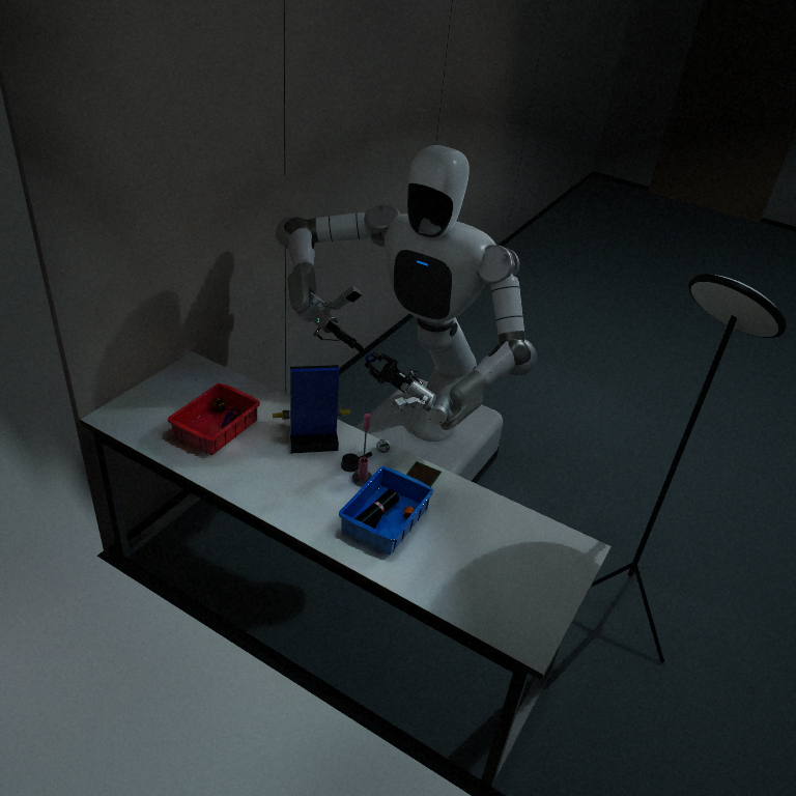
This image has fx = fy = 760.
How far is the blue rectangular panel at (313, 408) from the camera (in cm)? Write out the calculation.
Physical size ~ 14.6 cm
Edge pixels: (290, 409), (337, 408)
Size in pixels = sqrt((337 - 290)**2 + (409 - 408)**2) = 47 px
Depth = focal length * physical size / size in pixels = 760 * 14.6 / 47 = 236.1 cm
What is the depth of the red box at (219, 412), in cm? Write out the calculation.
Physical size ~ 25.1 cm
Edge pixels: (183, 441), (245, 393)
Size in pixels = sqrt((245 - 183)**2 + (441 - 393)**2) = 78 px
Depth = focal length * physical size / size in pixels = 760 * 25.1 / 78 = 244.6 cm
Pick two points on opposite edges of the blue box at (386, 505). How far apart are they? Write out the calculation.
Physical size ~ 24.6 cm
Edge pixels: (359, 540), (410, 476)
Size in pixels = sqrt((410 - 359)**2 + (540 - 476)**2) = 82 px
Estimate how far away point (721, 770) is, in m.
2.33
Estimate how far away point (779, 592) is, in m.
2.93
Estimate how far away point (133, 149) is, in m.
2.21
